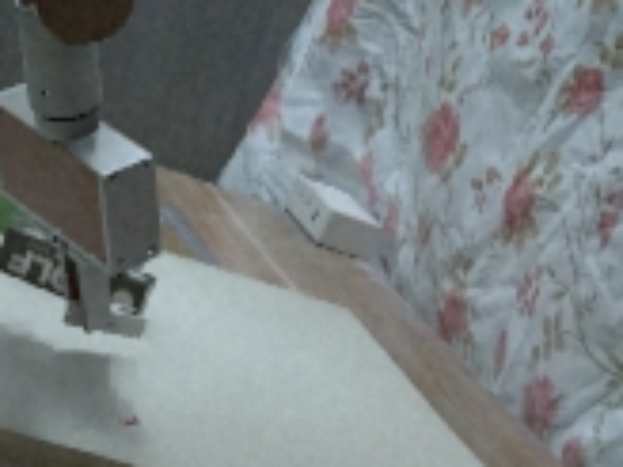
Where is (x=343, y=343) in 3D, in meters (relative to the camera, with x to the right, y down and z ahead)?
(0.030, 0.103, 1.895)

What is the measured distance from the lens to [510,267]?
6.633 feet

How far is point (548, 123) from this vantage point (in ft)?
6.59

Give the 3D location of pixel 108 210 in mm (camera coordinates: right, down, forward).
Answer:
(-140, -16, 1399)

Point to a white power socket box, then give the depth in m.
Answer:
(339, 233), 2.338 m

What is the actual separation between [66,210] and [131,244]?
5.8 centimetres

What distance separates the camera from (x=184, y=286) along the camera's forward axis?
185.5 cm

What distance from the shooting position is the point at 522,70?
207.1 centimetres

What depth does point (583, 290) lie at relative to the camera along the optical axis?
6.194 ft

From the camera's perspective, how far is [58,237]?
149.5 centimetres

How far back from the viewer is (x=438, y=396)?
1.90m

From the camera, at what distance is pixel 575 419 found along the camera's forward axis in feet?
6.14
